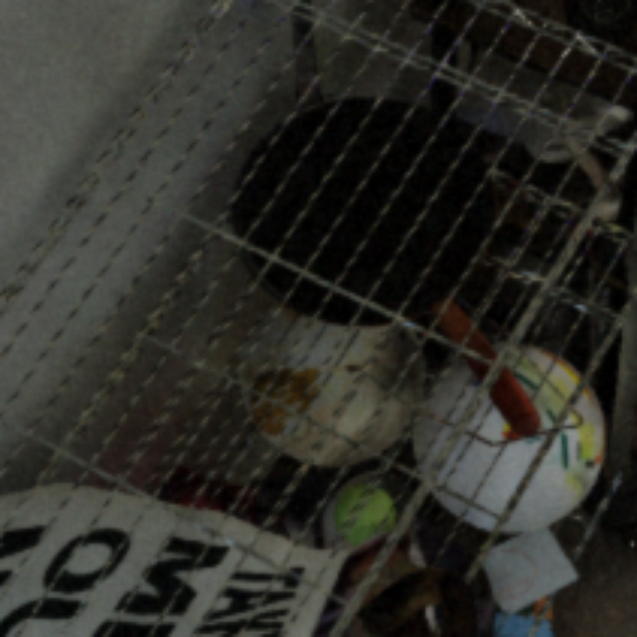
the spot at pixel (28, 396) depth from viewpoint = 2.27 m
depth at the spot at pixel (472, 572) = 2.23 m
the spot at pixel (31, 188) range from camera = 2.08 m
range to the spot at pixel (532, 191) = 2.53 m
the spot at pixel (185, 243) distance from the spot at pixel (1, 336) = 0.36 m
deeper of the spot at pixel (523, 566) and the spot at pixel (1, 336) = the spot at pixel (523, 566)
